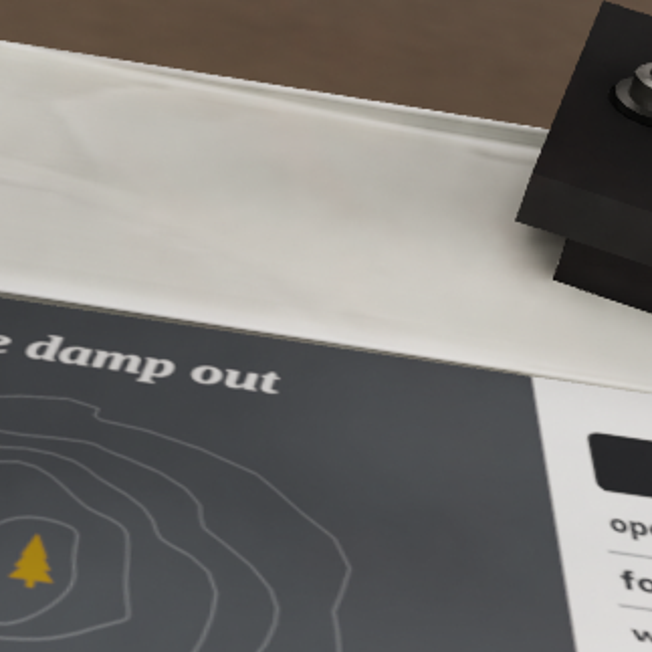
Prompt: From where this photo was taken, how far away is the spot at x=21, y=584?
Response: 23.8 centimeters

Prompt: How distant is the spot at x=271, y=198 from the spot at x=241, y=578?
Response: 9.8 centimeters

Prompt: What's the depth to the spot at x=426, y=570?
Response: 25.8 centimeters

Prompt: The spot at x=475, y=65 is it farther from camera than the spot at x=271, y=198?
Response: Yes

